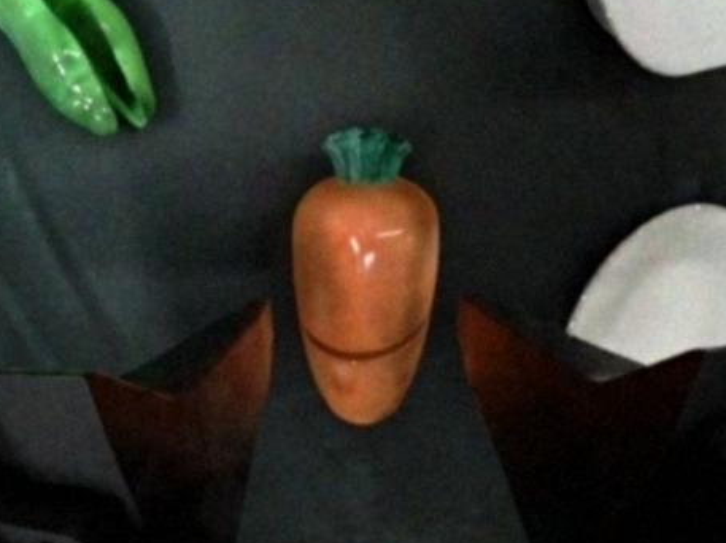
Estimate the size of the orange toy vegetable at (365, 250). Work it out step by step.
Actual span ≈ 5.0 cm
Edge pixels: (365, 133), (365, 360)
Span in pixels = 360 - 133 = 227 px
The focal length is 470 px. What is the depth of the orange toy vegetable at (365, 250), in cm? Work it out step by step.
Depth = focal length · actual span / span in pixels = 470 · 5.0 / 227 = 10.4 cm
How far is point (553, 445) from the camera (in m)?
0.07
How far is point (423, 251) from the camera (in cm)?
9.8
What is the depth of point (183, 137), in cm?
11.4
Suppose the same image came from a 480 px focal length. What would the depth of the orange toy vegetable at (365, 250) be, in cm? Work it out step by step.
Depth = focal length · actual span / span in pixels = 480 · 5.0 / 227 = 10.6 cm
